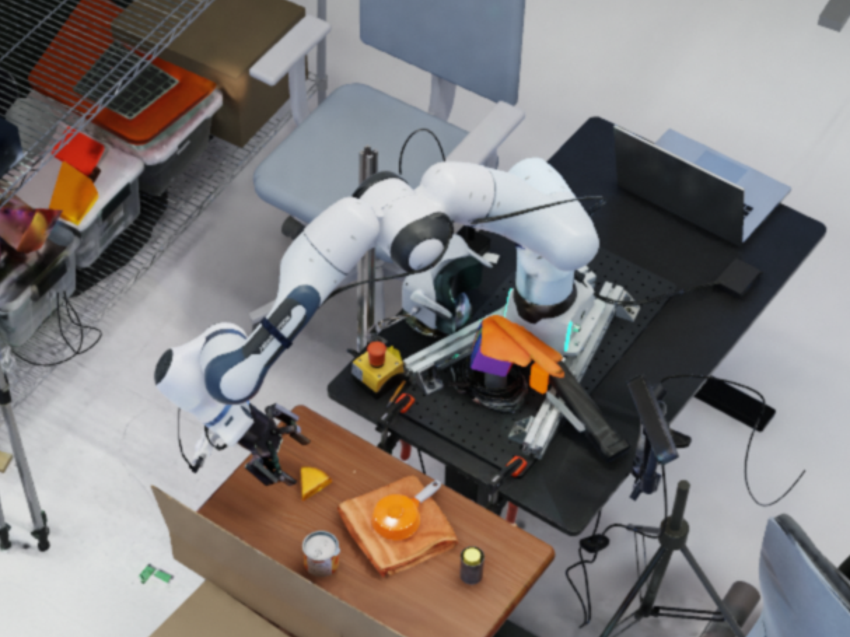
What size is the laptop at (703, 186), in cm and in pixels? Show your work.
Actual size ≈ 37.2 cm
Edges: (614, 143), (767, 217)
Size in the image = sqrt((767 - 614)^2 + (217 - 143)^2) = 170 px
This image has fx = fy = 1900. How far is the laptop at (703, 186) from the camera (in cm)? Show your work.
Depth = focal length * actual size / size in the image = 1900 * 37.2 / 170 = 415.8 cm
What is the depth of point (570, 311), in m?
3.710
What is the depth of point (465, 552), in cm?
343.5
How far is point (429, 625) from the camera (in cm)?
341.9
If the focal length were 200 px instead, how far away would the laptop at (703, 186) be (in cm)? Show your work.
Depth = focal length * actual size / size in the image = 200 * 37.2 / 170 = 43.8 cm
